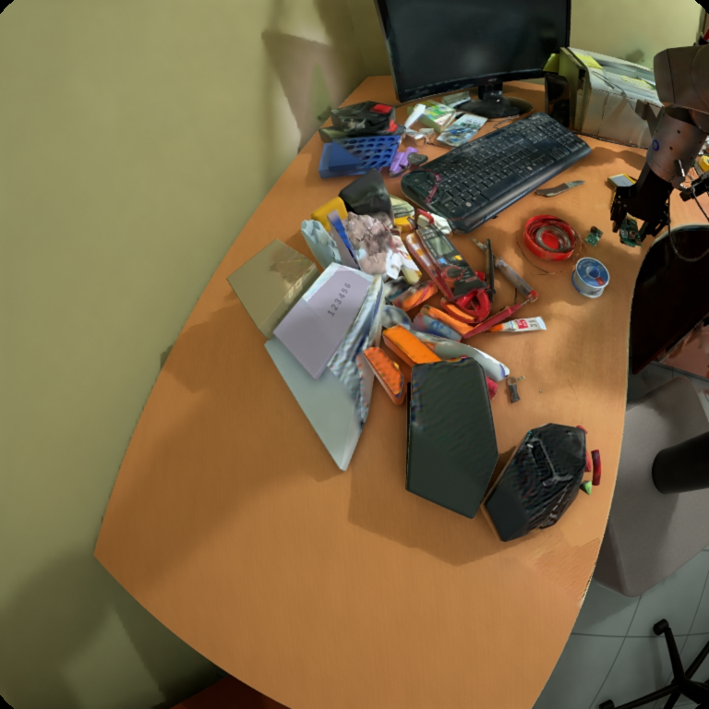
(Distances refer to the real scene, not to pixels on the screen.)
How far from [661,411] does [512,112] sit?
88.4 cm

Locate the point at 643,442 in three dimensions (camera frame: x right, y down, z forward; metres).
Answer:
(0.769, 0.234, 0.648)

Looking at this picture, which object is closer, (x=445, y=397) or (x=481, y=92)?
(x=445, y=397)

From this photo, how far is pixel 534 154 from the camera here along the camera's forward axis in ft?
1.68

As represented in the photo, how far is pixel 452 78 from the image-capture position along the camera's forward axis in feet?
1.84

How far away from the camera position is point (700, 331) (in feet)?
1.97

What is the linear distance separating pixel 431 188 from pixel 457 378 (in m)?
0.34

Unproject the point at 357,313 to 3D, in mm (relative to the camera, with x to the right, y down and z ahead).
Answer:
(4, -48, 398)

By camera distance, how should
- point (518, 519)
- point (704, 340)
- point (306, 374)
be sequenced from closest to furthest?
point (518, 519) → point (306, 374) → point (704, 340)

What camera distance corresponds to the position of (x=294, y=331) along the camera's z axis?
1.272 ft

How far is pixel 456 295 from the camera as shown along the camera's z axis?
0.41 m

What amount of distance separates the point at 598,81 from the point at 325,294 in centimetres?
75.8

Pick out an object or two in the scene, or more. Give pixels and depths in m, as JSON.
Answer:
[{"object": "flat rectangular packet", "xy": [452, 136], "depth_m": 0.596}, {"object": "red clamp meter", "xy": [430, 254], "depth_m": 0.448}, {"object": "black keyboard", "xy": [474, 178], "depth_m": 0.503}]

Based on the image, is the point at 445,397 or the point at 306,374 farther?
the point at 306,374

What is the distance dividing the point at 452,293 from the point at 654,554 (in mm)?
882

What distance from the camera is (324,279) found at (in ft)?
1.31

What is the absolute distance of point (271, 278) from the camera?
1.335ft

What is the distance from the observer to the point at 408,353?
0.40m
